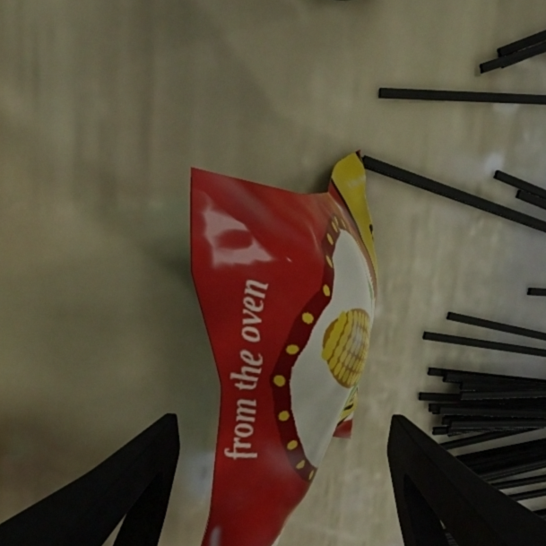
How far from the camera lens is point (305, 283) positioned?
3.14 inches

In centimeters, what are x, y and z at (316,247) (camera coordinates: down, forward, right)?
(-0.6, 8.6, 1.0)

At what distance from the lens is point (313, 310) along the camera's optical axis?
0.082 meters

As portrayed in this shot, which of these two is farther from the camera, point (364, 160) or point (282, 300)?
point (364, 160)

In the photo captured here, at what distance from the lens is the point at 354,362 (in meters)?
0.101

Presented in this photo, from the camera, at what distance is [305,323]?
8.1 cm

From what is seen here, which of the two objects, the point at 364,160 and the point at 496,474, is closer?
the point at 364,160

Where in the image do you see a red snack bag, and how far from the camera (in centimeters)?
[251, 292], 7.5 centimeters

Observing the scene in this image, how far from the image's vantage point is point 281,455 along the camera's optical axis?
8.3 cm

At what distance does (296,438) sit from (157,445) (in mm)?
35

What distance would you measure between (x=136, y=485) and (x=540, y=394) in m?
0.226

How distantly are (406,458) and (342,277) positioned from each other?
0.047 meters

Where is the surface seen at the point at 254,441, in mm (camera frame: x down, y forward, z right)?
(36, 79, -4)

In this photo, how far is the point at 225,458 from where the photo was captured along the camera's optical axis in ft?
0.251

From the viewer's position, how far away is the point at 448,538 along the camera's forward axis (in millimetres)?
225

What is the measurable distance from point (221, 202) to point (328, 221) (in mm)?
37

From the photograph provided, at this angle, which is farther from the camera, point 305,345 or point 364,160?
point 364,160

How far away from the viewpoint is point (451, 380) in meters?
0.204
